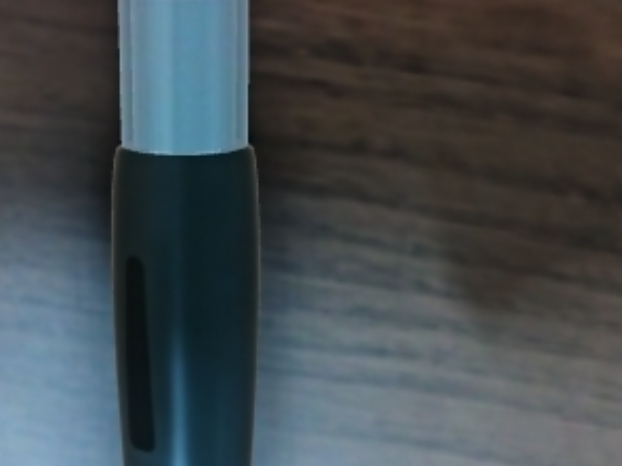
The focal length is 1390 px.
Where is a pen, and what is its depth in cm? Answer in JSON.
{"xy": [179, 22], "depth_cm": 10.2}
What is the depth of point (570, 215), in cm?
11.7
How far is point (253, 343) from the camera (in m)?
0.111
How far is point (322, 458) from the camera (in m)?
0.123
